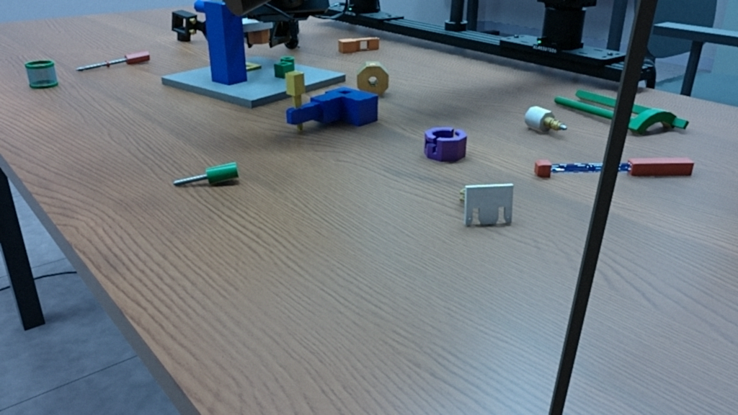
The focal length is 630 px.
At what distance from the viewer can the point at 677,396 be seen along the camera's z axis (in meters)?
0.34

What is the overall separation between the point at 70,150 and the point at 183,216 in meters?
0.23

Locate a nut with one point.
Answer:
(450, 151)

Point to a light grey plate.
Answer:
[485,202]

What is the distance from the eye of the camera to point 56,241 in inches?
21.54

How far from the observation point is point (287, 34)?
1.00 m

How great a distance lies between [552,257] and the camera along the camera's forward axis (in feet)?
1.58

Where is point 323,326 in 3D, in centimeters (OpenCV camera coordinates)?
(-2.9, 7.5, 40.3)

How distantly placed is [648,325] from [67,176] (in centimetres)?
53.5

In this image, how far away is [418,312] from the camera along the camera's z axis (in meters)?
0.42

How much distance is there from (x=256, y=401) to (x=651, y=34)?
187.3 centimetres

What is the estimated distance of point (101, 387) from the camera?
1.42 m

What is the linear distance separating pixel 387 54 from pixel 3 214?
99.4cm

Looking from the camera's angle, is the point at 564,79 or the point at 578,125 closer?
the point at 578,125

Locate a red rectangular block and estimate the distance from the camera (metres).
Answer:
[685,164], 0.626 metres

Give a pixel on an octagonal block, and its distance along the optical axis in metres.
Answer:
[367,87], 0.886 metres

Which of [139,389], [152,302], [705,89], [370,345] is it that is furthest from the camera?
[705,89]

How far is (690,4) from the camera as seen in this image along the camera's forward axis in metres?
1.98

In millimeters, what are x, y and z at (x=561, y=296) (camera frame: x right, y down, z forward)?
(132, 61, 435)

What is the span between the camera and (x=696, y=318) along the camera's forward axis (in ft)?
1.35

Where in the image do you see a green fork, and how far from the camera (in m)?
(651, 117), 0.742 m

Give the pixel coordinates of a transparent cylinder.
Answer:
(39, 74)

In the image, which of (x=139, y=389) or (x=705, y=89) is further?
(x=705, y=89)
